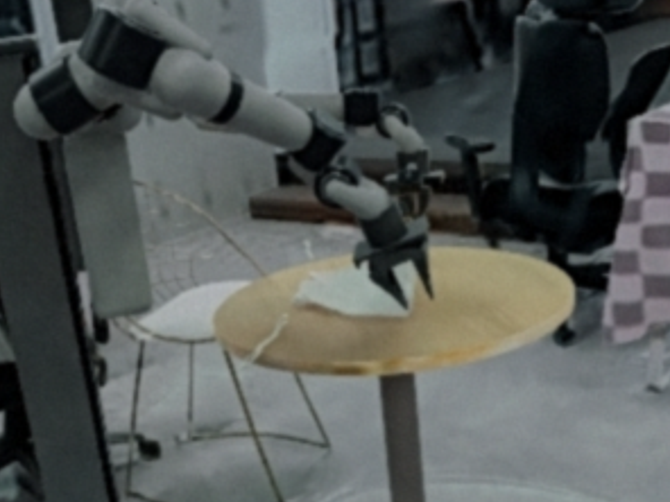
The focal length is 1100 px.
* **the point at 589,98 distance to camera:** 3.3 metres
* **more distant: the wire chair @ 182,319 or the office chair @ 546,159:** the office chair
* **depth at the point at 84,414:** 1.7 metres
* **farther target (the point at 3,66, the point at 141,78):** the point at 3,66
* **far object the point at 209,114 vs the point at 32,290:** the point at 32,290
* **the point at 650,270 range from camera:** 3.1 metres
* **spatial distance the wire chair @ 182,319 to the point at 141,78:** 1.5 metres
